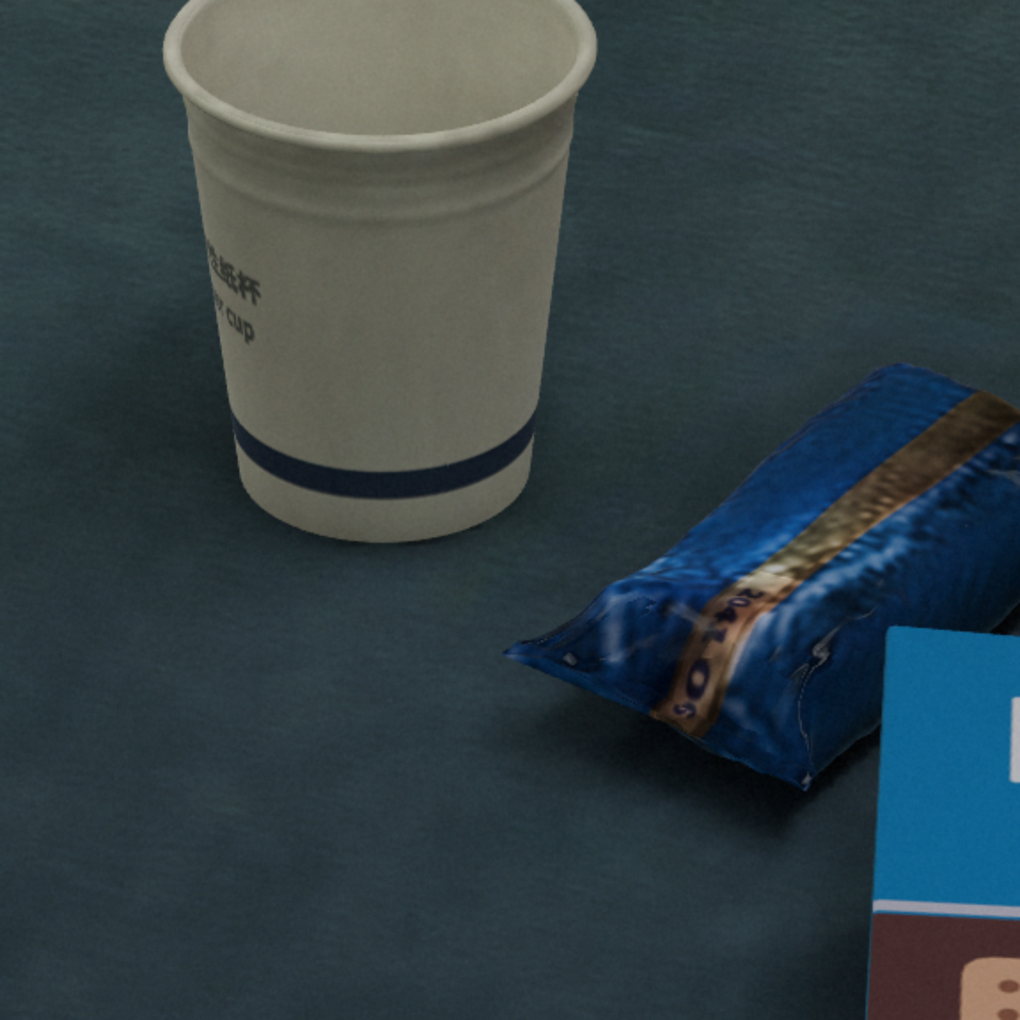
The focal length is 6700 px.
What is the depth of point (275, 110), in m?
1.174
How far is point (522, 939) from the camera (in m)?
1.067
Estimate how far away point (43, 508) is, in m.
1.169
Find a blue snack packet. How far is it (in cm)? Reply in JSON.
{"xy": [793, 635], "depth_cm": 109.4}
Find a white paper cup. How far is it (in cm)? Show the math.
Pixel: (415, 84)
Opposite edges: (202, 213), (555, 270)
Size in pixels = √((555 - 202)² + (270 - 213)²) = 358 px
Physical size ≈ 6.1 cm
Distance = focal length × physical size / size in pixels = 6700 × 6.1 / 358 = 114.2 cm
